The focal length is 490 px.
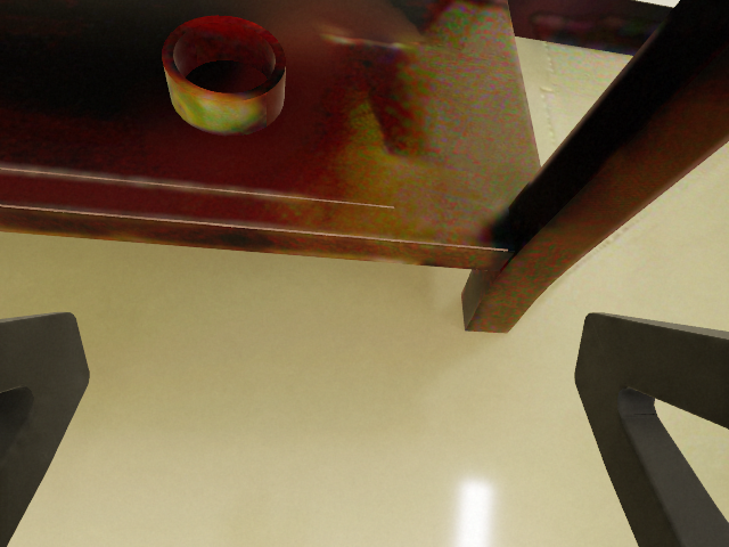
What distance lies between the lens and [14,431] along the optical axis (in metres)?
0.07

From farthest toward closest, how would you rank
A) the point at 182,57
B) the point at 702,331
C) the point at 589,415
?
the point at 182,57, the point at 589,415, the point at 702,331

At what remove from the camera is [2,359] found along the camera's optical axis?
0.07 m

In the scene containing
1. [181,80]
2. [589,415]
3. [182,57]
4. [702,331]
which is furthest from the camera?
[182,57]

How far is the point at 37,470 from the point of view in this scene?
7.7 cm

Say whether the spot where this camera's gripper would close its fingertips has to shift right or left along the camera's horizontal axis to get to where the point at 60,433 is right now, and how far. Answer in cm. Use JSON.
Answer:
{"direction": "left", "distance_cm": 4.5}

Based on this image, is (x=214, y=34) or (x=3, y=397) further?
(x=214, y=34)

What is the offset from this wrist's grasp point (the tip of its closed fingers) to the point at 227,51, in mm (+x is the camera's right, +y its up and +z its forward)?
(-108, 197, 321)

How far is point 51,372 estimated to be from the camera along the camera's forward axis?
0.08 metres

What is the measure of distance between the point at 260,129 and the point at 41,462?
347 millimetres

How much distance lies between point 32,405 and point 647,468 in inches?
3.58

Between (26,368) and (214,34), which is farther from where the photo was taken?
(214,34)

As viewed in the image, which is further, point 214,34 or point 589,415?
point 214,34

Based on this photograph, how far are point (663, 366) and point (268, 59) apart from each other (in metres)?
0.40

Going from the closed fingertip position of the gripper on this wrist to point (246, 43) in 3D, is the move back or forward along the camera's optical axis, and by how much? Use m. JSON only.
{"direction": "forward", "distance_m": 0.312}

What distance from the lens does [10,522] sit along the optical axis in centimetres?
7.1

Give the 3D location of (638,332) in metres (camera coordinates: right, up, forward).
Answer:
(0.039, -0.008, 0.070)

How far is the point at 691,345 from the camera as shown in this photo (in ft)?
0.19

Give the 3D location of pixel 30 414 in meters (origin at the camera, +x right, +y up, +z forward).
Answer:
(-0.051, -0.021, 0.075)

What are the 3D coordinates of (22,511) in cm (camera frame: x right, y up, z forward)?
(-5.1, -3.5, 7.4)

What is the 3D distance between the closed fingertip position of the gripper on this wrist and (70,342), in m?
0.04

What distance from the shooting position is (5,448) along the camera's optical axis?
0.07 m

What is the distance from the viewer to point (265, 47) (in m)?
0.39

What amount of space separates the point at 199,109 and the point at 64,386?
12.54 inches

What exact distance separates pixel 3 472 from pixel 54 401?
0.042 ft

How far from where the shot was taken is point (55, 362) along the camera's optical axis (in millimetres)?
81
